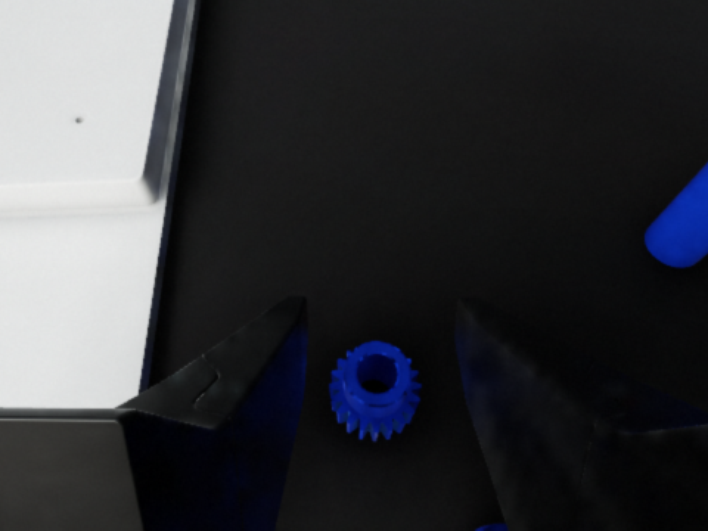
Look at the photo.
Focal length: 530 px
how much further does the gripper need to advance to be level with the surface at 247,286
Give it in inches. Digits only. 1.6
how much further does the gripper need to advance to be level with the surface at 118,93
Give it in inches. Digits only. 2.8
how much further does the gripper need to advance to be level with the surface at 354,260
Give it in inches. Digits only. 1.8
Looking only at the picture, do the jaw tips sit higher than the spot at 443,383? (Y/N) Y
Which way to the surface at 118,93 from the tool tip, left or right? left
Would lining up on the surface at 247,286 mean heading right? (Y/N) N
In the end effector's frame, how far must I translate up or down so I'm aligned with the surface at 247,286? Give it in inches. down: 0.5
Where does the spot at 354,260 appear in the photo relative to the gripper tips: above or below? above
